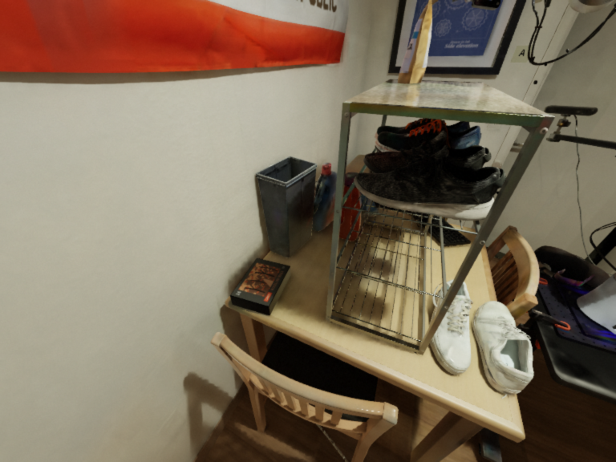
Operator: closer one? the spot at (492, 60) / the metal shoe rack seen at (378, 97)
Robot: the metal shoe rack seen at (378, 97)
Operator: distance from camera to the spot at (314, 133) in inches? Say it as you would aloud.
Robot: forty-eight inches
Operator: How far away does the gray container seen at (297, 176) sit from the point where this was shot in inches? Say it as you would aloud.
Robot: thirty-three inches
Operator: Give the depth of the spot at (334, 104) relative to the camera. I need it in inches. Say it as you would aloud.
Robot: fifty-three inches
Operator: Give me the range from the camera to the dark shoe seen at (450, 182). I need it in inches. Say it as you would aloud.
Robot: eighteen inches
